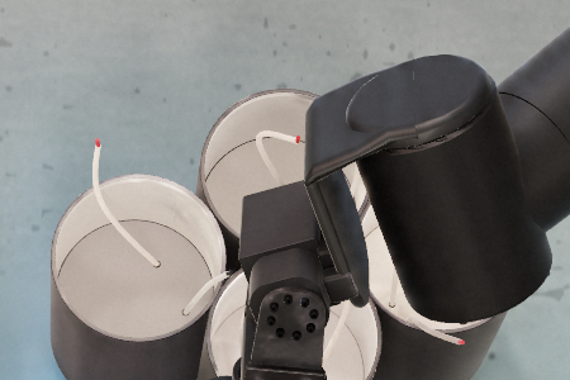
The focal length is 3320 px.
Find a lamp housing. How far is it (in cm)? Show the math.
Pixel: (148, 314)
Opposite edges: (50, 255), (210, 308)
Span in the image = sqrt((210 - 50)**2 + (308 - 255)**2) = 169 px
True span ~ 10.0 cm
Depth = focal length * true span / span in the image = 3320 * 10.0 / 169 = 196.4 cm
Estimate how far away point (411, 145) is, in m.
1.620
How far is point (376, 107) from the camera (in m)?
1.646
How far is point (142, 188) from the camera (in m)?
2.003
